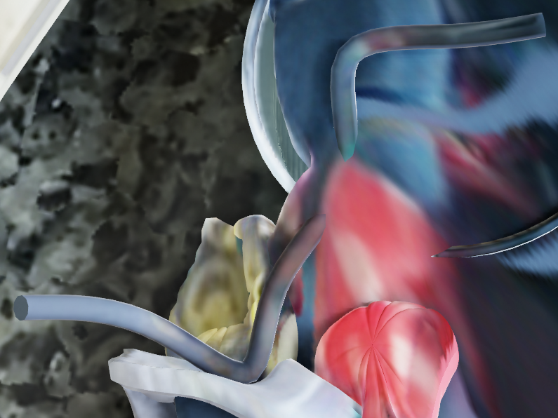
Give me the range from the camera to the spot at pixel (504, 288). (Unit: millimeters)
521 mm.

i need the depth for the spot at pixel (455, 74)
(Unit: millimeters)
520 mm.

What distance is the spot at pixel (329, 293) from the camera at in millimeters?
521 mm.

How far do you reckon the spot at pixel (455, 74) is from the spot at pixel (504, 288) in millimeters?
39 mm.

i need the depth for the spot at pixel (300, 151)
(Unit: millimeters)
522 mm.

